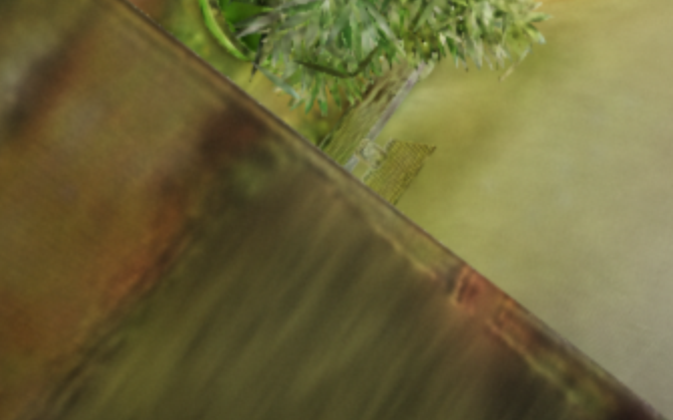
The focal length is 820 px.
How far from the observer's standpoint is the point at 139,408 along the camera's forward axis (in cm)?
25.3

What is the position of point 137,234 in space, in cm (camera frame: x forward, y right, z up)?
(24.5, -5.9, -0.7)

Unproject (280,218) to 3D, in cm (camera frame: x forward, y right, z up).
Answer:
(25.7, -1.7, -0.2)

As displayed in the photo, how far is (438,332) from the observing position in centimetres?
28.0

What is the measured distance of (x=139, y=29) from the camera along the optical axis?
0.774ft

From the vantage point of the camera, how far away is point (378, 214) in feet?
0.88

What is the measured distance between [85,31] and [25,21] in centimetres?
1.6

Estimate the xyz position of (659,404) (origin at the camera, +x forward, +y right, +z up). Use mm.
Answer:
(382, 151, -91)

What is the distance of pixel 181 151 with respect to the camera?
24.5cm

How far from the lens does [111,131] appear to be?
0.24 m

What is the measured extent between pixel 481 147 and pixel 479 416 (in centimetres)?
42.8

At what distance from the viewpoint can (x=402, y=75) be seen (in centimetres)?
94.4

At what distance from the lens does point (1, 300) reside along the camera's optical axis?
0.24 m

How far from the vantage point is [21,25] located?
22.6 centimetres
